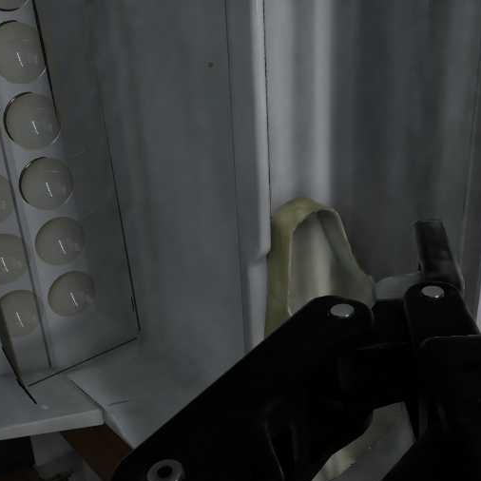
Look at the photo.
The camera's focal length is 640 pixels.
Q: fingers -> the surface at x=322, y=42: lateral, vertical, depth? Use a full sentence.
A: Measured from the fingertips in the gripper frame, the surface at x=322, y=42 lies 4.3cm left, 3.5cm up and 12.0cm forward.
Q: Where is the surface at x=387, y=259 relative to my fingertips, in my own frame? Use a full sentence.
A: The gripper-frame move from the fingertips to the surface at x=387, y=259 is 1.0cm left, 7.8cm down and 14.9cm forward.
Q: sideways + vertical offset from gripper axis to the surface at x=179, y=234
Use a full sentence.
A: Aligning the claw with the surface at x=179, y=234 in gripper coordinates takes 16.9cm left and 15.0cm down.
